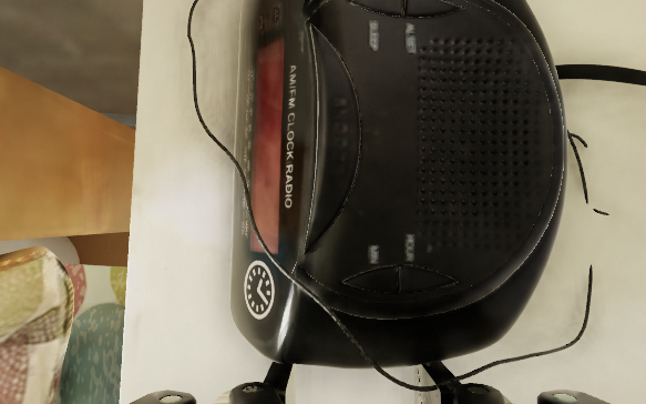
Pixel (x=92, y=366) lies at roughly 38 cm from the camera.
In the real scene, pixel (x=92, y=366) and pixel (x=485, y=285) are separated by 37 cm, point to point.
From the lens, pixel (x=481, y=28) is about 13 cm away.
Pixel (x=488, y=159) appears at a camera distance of 12 cm.
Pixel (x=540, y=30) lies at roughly 14 cm from the camera.
